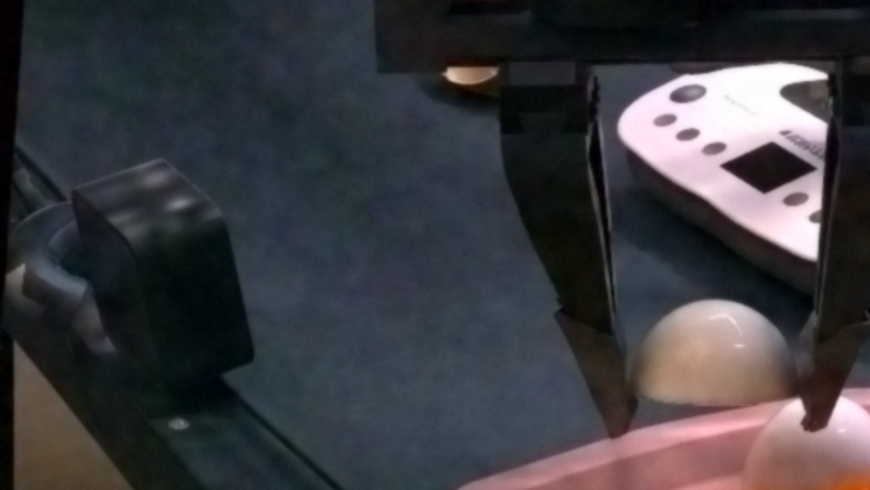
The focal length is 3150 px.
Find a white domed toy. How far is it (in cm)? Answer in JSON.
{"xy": [682, 367], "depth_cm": 71.8}
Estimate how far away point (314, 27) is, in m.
1.143
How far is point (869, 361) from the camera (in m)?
0.888
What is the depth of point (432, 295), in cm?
90.7
